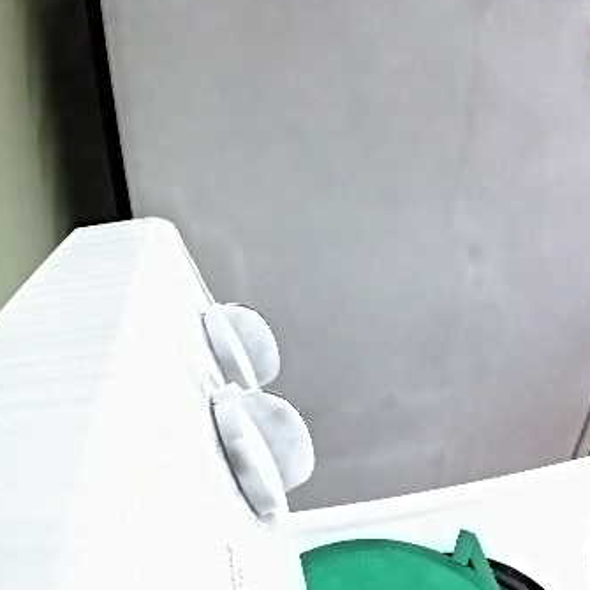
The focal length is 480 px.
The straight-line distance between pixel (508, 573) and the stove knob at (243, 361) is 26.5 centimeters.
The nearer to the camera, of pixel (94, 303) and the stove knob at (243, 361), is pixel (94, 303).
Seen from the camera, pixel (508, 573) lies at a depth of 29.4 centimeters.
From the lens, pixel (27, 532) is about 5.5 centimeters away.
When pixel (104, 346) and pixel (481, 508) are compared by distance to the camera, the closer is pixel (104, 346).
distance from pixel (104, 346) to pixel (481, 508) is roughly 36.8 centimeters
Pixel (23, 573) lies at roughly 4.8 centimeters from the camera.
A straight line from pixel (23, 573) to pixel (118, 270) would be 13.3 centimeters long.
